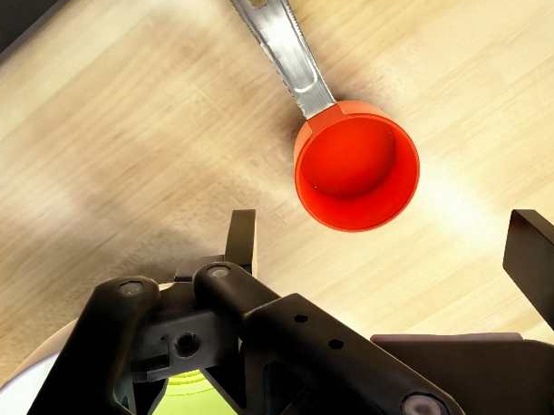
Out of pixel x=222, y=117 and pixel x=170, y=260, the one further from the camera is pixel x=170, y=260.
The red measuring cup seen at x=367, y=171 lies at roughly 245 millimetres from the camera.
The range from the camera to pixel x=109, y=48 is 203 millimetres.
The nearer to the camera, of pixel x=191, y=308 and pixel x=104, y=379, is pixel x=104, y=379.
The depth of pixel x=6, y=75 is 204 millimetres.
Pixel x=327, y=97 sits 200 millimetres from the camera.
